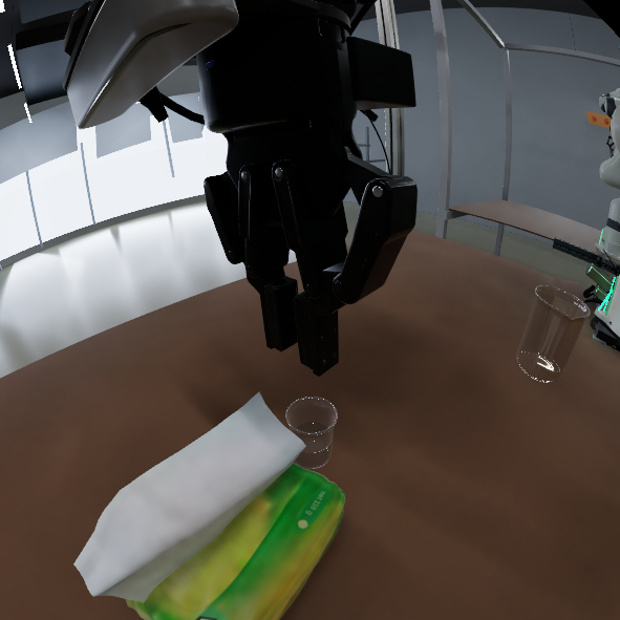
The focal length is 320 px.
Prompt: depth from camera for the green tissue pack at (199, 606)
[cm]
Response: ~9 centimeters

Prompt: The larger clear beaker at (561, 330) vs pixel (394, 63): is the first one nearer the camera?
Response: no

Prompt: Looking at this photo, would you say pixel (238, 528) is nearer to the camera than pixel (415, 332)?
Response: yes

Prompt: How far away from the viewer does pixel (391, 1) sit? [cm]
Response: ~59 centimeters

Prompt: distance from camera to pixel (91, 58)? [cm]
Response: ~6 centimeters

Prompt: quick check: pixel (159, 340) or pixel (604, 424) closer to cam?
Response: pixel (604, 424)

